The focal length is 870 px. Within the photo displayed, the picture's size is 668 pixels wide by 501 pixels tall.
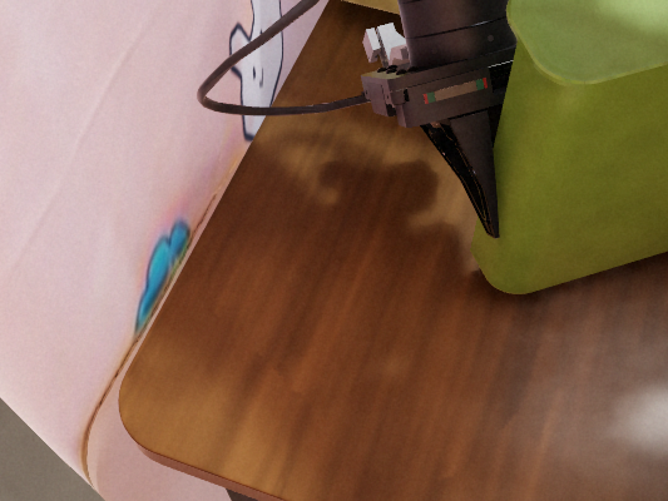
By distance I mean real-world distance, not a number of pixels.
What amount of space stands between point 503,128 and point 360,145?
19.8cm

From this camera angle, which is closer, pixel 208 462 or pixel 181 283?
pixel 208 462

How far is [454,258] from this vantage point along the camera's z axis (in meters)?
0.56

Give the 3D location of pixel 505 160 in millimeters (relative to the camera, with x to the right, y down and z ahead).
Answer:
(87, -45, 441)

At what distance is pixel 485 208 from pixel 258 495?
0.20 meters

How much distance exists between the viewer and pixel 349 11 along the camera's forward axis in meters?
0.69

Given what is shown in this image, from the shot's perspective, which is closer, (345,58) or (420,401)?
(420,401)

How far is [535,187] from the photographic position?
0.43m

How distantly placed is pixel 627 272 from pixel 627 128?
174 millimetres

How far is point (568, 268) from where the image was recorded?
0.51 metres

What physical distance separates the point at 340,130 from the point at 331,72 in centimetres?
5.9

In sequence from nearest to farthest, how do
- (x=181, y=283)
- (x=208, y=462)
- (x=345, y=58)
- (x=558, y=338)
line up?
(x=208, y=462) < (x=558, y=338) < (x=181, y=283) < (x=345, y=58)

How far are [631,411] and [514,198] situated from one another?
0.494 feet

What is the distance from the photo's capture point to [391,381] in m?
0.52

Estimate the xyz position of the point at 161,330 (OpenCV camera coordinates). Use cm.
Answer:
(-10.8, 5.0, 54.3)

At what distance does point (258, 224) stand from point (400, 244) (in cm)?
9.6

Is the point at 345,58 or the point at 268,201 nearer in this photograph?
the point at 268,201

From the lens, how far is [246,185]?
60.3 cm

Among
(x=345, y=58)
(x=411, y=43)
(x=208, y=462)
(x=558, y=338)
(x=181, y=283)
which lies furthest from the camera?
(x=345, y=58)

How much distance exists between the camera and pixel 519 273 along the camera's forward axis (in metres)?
0.50

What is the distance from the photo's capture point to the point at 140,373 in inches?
20.77

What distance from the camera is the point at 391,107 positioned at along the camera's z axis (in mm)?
448

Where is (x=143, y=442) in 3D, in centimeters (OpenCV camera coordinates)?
(-11.0, 11.1, 50.3)
